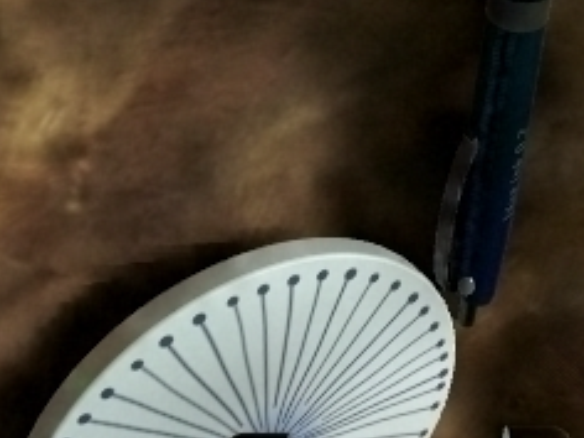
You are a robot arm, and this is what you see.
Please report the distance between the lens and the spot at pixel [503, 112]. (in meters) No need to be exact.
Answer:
0.19m
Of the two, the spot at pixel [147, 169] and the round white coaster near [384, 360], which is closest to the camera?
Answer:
the spot at pixel [147, 169]
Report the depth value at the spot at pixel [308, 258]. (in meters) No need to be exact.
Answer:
0.20m
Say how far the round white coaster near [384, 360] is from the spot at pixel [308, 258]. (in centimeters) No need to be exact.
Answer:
4cm
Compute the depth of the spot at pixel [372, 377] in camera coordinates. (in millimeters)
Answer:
231mm
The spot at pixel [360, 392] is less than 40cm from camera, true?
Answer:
yes
